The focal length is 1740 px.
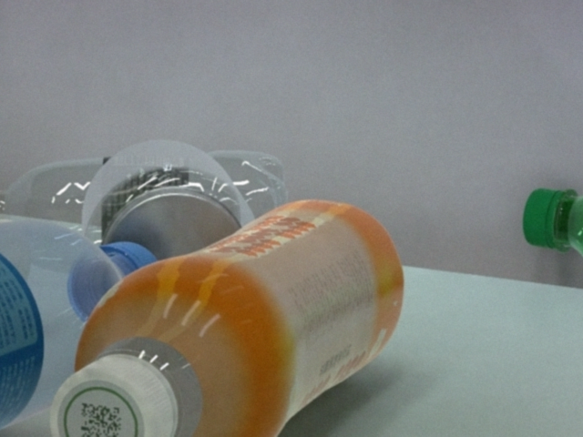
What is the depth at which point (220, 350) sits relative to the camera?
1.585 feet

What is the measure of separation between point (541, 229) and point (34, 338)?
0.392 meters

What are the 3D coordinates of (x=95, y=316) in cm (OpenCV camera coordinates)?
(-5.6, 2.8, 50.0)

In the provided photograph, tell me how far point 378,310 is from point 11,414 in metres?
0.141

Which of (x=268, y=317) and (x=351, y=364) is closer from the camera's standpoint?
(x=268, y=317)

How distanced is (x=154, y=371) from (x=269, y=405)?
0.152 feet

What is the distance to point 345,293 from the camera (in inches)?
22.65

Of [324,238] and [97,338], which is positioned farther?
[324,238]

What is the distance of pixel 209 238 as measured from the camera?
2.195ft

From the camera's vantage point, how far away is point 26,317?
0.528 metres

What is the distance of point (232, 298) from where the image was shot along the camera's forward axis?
0.493 metres

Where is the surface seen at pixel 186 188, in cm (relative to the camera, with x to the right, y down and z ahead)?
(-4.1, -1.1, 67.5)

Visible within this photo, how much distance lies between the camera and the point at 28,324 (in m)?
0.528

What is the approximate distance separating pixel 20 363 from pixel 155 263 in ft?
0.175

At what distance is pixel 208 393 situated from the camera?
478 millimetres

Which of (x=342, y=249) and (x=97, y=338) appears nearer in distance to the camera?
(x=97, y=338)

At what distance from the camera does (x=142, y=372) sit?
456 mm
